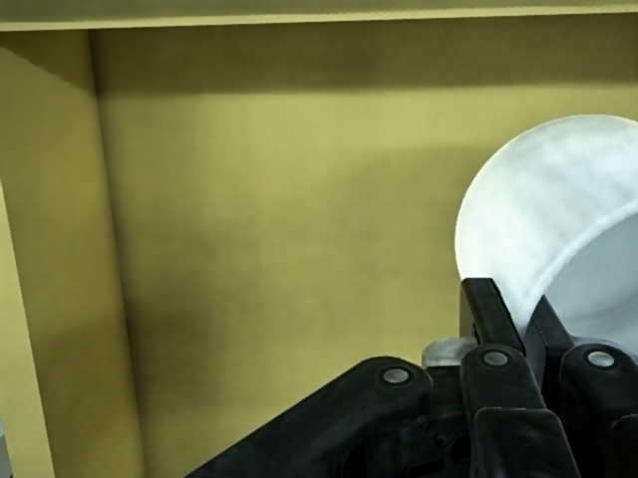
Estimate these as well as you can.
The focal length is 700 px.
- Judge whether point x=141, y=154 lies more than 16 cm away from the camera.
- Yes.
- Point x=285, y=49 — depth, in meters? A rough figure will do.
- Roughly 0.25 m from the viewpoint.
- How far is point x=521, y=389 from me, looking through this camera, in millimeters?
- Around 113 mm.
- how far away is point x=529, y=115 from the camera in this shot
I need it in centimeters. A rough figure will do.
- Point x=529, y=115 sits about 25 cm away.
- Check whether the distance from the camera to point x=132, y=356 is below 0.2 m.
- No.
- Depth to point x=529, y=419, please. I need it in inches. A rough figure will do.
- Point x=529, y=419 sits about 4 in away.
